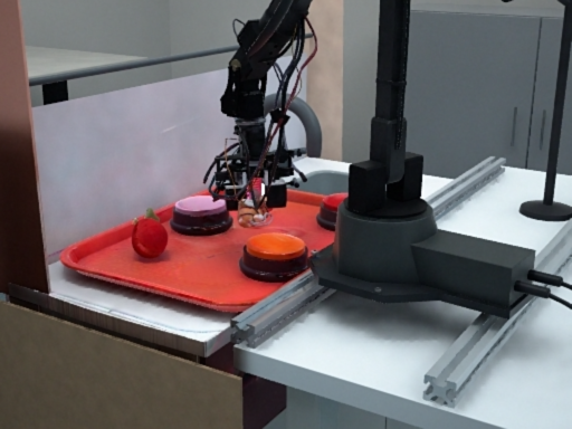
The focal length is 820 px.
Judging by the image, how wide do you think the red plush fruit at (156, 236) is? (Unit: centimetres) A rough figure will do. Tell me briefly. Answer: About 4 cm, judging by the image.
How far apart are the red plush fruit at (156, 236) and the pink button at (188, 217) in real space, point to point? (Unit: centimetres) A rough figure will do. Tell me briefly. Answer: About 10 cm apart.
